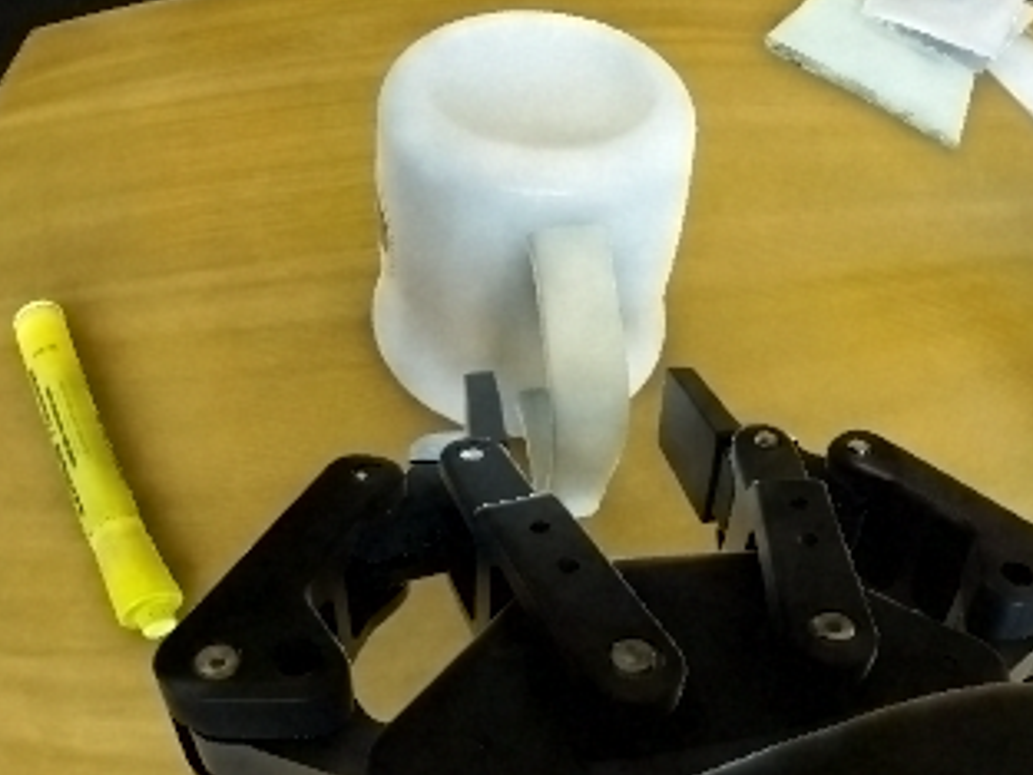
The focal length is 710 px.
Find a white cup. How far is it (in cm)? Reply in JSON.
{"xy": [557, 289], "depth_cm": 14.2}
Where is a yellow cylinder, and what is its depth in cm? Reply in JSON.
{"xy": [48, 382], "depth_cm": 19.4}
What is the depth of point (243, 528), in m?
0.185
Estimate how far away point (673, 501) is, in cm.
18.8
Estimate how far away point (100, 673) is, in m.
0.158
